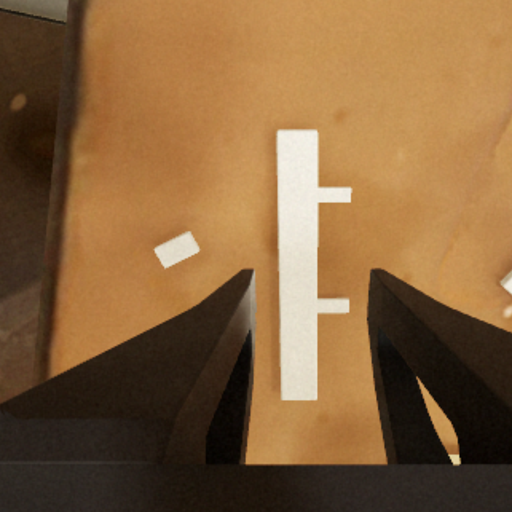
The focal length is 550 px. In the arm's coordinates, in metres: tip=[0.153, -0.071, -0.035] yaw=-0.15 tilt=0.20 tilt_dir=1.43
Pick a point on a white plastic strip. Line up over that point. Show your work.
White plastic strip: pixel (303, 147)
Going straight down, the gripper lands at: (307, 244)
Gap right in the image ≈ -0.001 m
Gap up in the image ≈ 0.029 m
Image right, in the arm's axes = (cos(yaw), sin(yaw)) = (cos(-0.15), sin(-0.15)) = (0.989, -0.149)
Image up, in the arm's axes = (-sin(yaw), cos(yaw)) = (0.149, 0.989)
Move = gap right · image right + gap up · image up = -0.001 · (0.989, -0.149) + 0.029 · (0.149, 0.989) = (0.003, 0.029) m
Target = tip + move = (0.153, -0.071) + (0.003, 0.029) = (0.156, -0.042) m
Distance to move = √(0.003² + 0.029²) = 0.029 m
Lined up to begin with (within 0.02 m)? 0.029 ≥ 0.02, so no
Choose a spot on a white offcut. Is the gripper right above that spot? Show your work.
White offcut: pixel (168, 256)
Going straight down, the gripper lands at: (307, 244)
Gap right in the image ≈ -0.041 m
Gap up in the image ≈ -0.004 m
Image right, in the arm's axes = (cos(yaw), sin(yaw)) = (cos(-0.15), sin(-0.15)) = (0.989, -0.149)
Image up, in the arm's axes = (-sin(yaw), cos(yaw)) = (0.149, 0.989)
Move = gap right · image right + gap up · image up = -0.041 · (0.989, -0.149) + (-0.004) · (0.149, 0.989) = (-0.041, 0.002) m
Target = tip + move = (0.153, -0.071) + (-0.041, 0.002) = (0.112, -0.069) m
Distance to move = √((-0.041)² + 0.002²) = 0.041 m
Lined up (within 0.02 m)? 0.041 ≥ 0.02, so no
